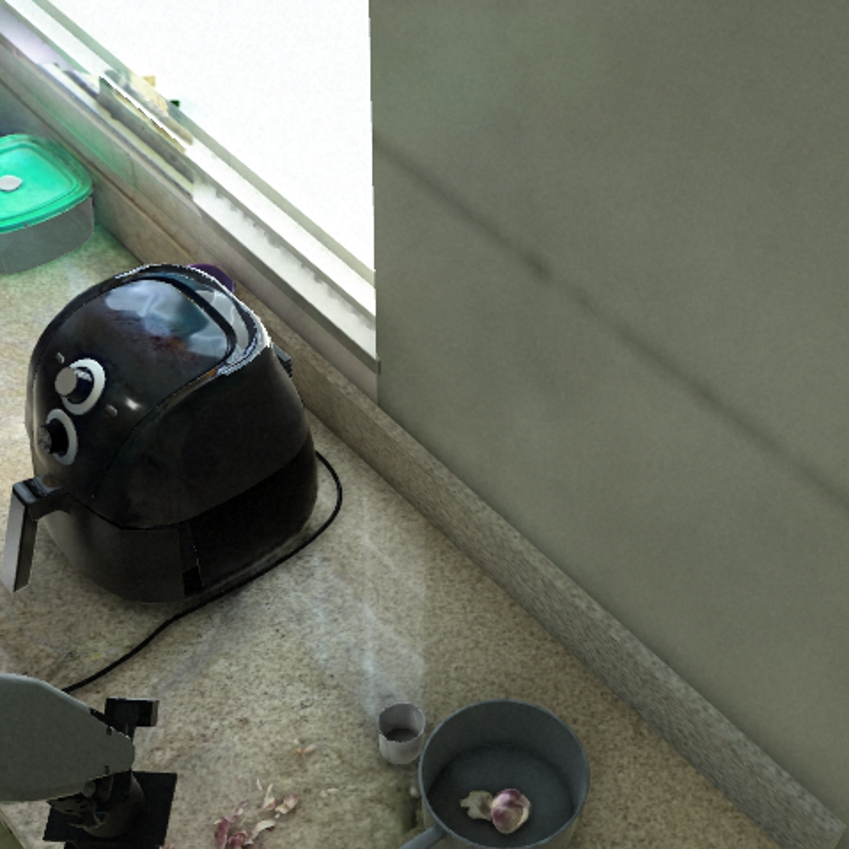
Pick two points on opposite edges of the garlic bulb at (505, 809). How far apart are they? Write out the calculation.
Real span ≈ 6.5 cm
Edges: (470, 792), (526, 820)
Span in the image = √((526 − 470)² + (820 − 792)²) = 63 px
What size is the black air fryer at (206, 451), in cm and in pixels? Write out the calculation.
Real span ≈ 35.5 cm
Edges: (69, 303), (289, 542)
Span in the image = √((289 − 69)² + (542 − 303)²) = 325 px
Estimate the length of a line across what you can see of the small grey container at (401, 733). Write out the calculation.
Real span ≈ 6.5 cm
Edges: (401, 701), (401, 763)
Span in the image = 763 − 701 = 62 px
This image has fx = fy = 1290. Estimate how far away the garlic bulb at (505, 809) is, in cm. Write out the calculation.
Distance = focal length × real span / span in the image = 1290 × 6.5 / 63 = 133.1 cm
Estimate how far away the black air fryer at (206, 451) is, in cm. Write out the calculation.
Distance = focal length × real span / span in the image = 1290 × 35.5 / 325 = 140.9 cm
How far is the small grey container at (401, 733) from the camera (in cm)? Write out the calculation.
Distance = focal length × real span / span in the image = 1290 × 6.5 / 62 = 135.2 cm
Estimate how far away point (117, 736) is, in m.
1.019
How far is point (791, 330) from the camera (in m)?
1.005
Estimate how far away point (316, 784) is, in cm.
135.4
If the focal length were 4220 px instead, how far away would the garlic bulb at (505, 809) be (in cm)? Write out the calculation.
Distance = focal length × real span / span in the image = 4220 × 6.5 / 63 = 435.4 cm
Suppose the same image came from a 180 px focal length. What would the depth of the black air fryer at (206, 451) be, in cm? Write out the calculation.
Distance = focal length × real span / span in the image = 180 × 35.5 / 325 = 19.7 cm
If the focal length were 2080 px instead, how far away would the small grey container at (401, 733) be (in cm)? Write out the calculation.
Distance = focal length × real span / span in the image = 2080 × 6.5 / 62 = 218.1 cm
